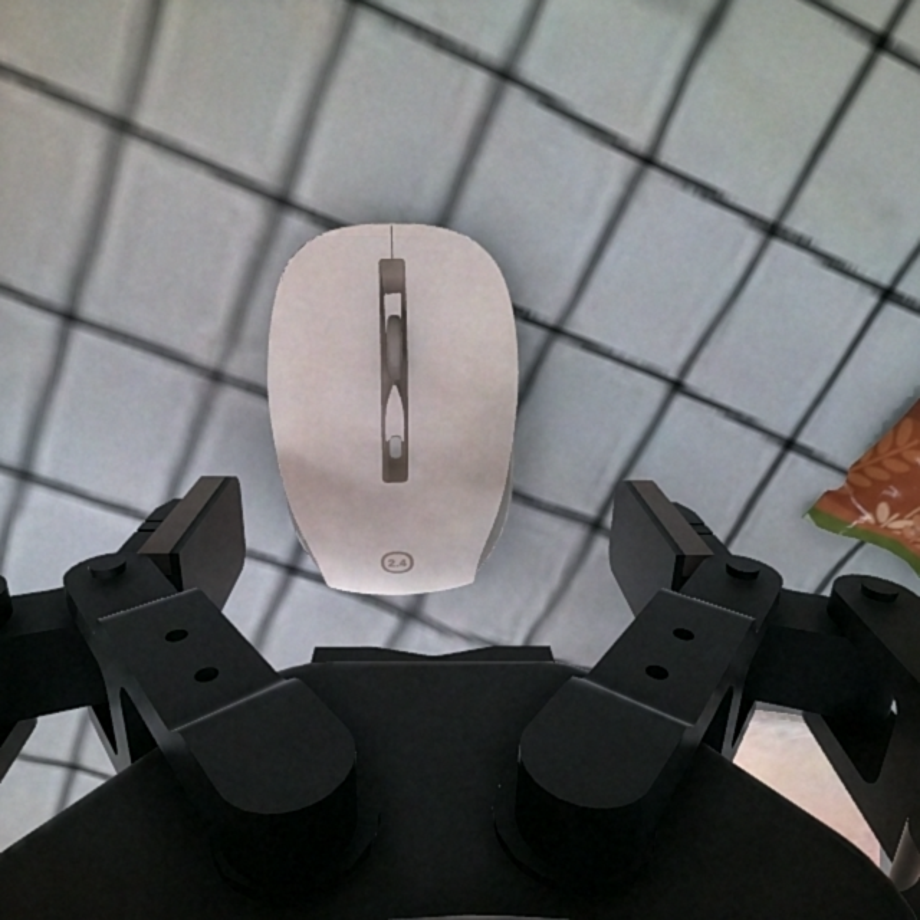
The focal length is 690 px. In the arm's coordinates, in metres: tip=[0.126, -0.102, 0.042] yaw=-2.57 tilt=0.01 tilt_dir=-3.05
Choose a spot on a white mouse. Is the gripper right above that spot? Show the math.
White mouse: at (348, 430)
Going straight down, the gripper lands at: (429, 498)
Offset right in the image ≈ -0.019 m
Offset up in the image ≈ 0.016 m
Image right, in the arm's axes = (cos(yaw), sin(yaw)) = (cos(-2.57), sin(-2.57)) = (-0.841, -0.541)
Image up, in the arm's axes = (-sin(yaw), cos(yaw)) = (0.541, -0.841)
Move = offset right × image right + offset up × image up = -0.019 × (-0.841, -0.541) + 0.016 × (0.541, -0.841) = (0.025, -0.003) m
Goal = tip + move = (0.126, -0.102) + (0.025, -0.003) = (0.151, -0.105) m
Distance to move = √(0.025² + (-0.003)²) = 0.025 m
Lined up (within 0.02 m)? 0.025 ≥ 0.02, so no
